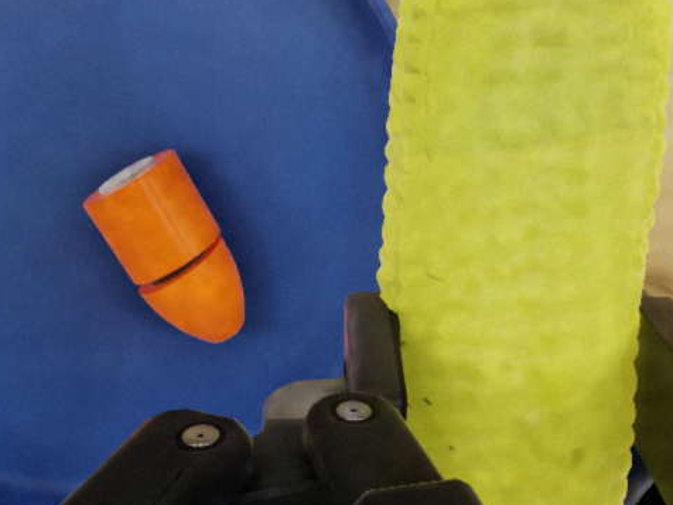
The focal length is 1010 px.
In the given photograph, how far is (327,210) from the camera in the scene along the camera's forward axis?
0.339 meters

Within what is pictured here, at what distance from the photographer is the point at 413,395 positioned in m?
0.153

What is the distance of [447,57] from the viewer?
0.470 feet

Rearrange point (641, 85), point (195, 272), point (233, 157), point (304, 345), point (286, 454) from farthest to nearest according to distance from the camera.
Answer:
point (304, 345)
point (233, 157)
point (195, 272)
point (641, 85)
point (286, 454)

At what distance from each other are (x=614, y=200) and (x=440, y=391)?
0.037 meters

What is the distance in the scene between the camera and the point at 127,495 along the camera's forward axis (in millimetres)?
106

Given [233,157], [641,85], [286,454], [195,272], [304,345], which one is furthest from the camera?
[304,345]

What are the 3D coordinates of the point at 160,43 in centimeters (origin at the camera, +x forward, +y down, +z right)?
(32.0, -6.6, -5.6)

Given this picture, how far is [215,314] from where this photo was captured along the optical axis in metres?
0.319

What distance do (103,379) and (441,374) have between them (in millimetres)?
231

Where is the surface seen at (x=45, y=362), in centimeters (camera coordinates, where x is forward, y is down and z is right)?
(35.4, 3.9, -10.2)

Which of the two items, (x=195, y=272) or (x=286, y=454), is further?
(x=195, y=272)

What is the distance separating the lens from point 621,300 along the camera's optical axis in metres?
0.150

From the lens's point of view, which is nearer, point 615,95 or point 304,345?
point 615,95

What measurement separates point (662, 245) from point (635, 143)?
21.7cm

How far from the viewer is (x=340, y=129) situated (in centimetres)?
33.0

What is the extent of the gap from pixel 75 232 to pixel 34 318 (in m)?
0.035

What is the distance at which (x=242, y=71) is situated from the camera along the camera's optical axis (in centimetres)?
32.3

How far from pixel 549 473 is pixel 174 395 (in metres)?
0.231

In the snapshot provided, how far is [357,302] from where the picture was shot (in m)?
0.159

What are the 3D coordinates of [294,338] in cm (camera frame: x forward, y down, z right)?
(35.3, 3.0, -1.5)

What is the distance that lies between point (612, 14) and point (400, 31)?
0.032m

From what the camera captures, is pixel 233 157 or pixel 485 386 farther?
pixel 233 157
